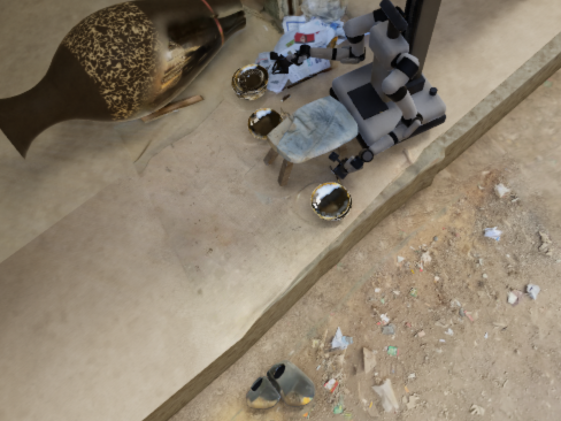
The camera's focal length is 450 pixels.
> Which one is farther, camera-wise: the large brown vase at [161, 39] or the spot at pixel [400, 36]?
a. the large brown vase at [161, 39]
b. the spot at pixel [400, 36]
a
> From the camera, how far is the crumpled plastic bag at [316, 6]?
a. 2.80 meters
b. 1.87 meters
a
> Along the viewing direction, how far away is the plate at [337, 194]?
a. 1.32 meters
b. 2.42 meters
b
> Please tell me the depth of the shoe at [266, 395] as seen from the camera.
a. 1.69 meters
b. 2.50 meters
b
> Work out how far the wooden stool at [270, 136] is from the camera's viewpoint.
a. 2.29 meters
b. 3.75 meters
a
